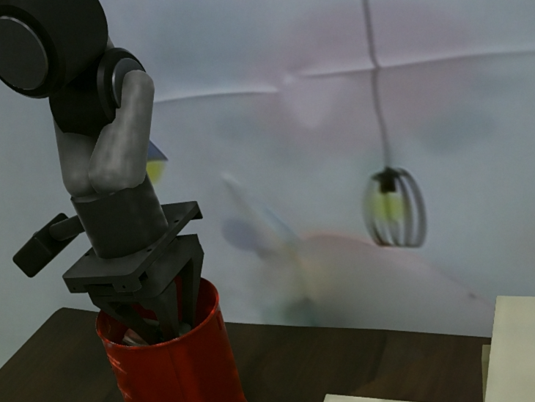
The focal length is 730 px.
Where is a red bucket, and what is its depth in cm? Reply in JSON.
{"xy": [207, 398], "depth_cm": 55.4}
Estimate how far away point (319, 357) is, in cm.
65.3
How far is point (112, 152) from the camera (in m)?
0.483
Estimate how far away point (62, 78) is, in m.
0.449
